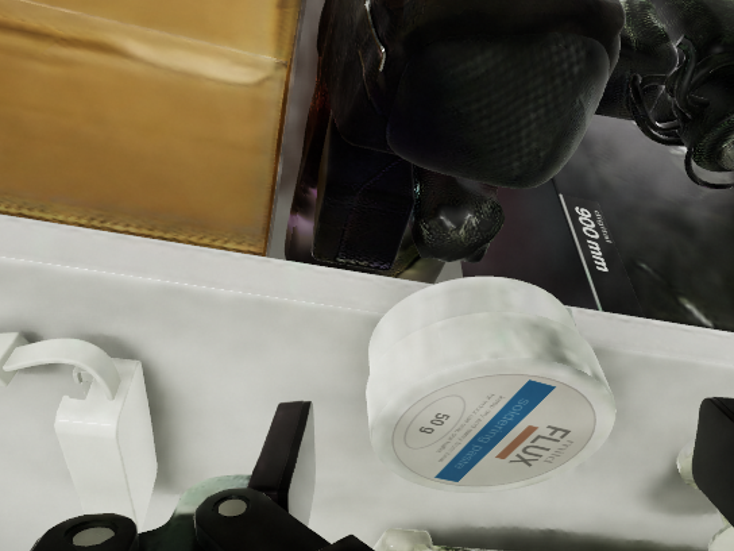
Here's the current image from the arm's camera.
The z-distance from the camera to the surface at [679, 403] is 21.1 cm.
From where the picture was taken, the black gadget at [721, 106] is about 41.3 cm away.
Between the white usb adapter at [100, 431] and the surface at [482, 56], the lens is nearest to the white usb adapter at [100, 431].
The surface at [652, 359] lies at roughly 19.4 cm from the camera.
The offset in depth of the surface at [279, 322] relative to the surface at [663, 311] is -16.8 cm.
